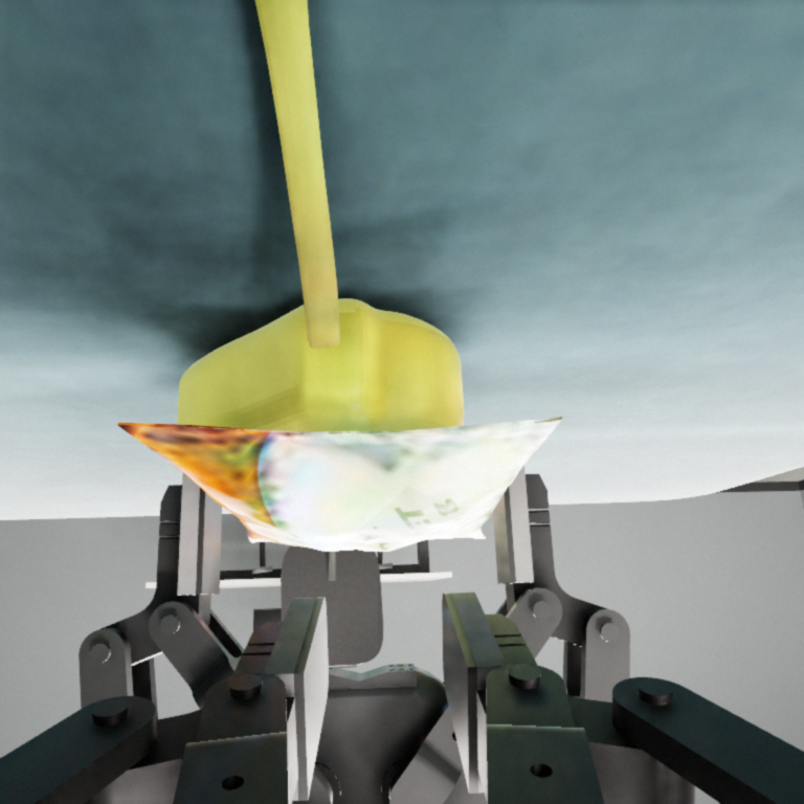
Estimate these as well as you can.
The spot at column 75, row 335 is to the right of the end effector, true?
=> No.
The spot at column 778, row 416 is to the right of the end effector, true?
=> Yes.
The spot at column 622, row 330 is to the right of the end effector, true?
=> Yes.
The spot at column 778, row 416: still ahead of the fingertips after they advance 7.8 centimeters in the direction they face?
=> Yes.
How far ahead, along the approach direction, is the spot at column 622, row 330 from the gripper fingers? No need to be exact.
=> 7 centimeters.
